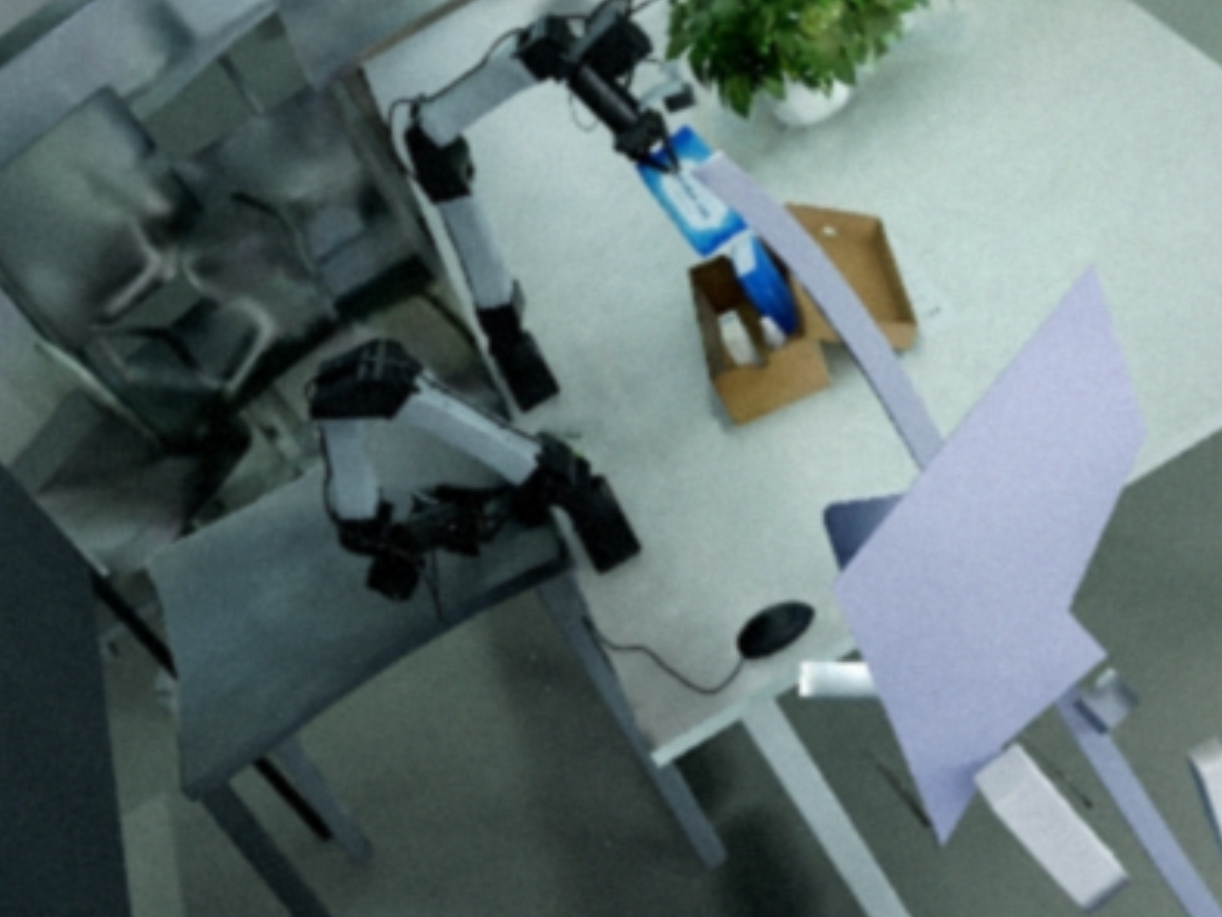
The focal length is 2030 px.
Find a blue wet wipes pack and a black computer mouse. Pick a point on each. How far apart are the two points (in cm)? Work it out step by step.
Blue wet wipes pack: pixel (701, 206), depth ≈ 291.5 cm
Black computer mouse: pixel (785, 629), depth ≈ 249.2 cm
Offset across the image ≈ 61.6 cm
Depth offset = 291.5 - 249.2 = 42.3 cm
Straight-line distance = sqrt(offset across the image^2 + depth offset^2) = sqrt(61.6^2 + 42.3^2) = 74.7 cm
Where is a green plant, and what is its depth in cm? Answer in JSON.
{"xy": [806, 73], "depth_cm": 317.3}
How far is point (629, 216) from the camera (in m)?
3.390
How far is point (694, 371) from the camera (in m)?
2.996
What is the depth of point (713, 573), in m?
2.658
